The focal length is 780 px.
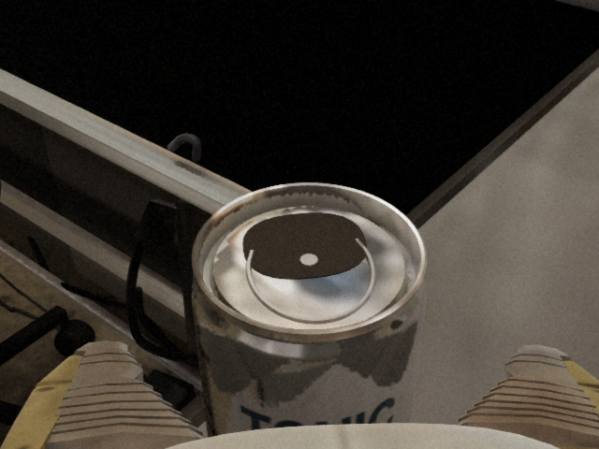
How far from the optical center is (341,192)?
0.189 metres

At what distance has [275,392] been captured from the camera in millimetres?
161

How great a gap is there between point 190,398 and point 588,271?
1054mm

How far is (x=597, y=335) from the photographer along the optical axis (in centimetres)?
33.4

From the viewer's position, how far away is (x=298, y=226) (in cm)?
18.2

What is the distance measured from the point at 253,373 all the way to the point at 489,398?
4.8 centimetres

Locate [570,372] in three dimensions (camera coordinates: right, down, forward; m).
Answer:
(0.060, 0.033, 0.173)

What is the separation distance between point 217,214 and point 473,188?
265mm

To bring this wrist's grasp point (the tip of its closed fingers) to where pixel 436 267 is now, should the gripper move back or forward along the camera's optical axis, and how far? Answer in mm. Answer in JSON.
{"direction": "forward", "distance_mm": 157}

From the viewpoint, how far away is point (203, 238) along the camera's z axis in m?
0.175

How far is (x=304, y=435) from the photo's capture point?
0.089 m

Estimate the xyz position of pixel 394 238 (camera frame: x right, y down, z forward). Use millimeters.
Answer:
(22, 3, 183)

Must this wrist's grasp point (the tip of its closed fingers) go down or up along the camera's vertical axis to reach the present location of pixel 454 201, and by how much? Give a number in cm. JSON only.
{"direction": "up", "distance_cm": 5.2}

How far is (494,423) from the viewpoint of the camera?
128 mm

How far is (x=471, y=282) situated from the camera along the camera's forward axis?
361mm

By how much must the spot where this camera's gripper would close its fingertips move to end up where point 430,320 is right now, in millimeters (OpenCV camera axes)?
(53, 1, 129)

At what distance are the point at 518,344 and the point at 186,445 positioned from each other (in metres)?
0.263

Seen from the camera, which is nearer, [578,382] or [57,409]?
[57,409]

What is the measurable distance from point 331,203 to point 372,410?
51 millimetres

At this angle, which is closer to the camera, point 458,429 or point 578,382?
point 458,429

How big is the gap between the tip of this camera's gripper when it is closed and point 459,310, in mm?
150

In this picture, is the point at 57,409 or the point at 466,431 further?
the point at 57,409

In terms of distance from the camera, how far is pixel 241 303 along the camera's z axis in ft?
0.535

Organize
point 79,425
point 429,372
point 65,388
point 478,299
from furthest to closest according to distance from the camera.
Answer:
point 478,299
point 429,372
point 65,388
point 79,425

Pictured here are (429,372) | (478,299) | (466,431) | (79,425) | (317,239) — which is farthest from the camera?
(478,299)

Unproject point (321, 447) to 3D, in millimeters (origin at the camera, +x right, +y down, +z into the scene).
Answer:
(2, 24, 84)

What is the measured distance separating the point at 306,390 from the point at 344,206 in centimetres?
5.1
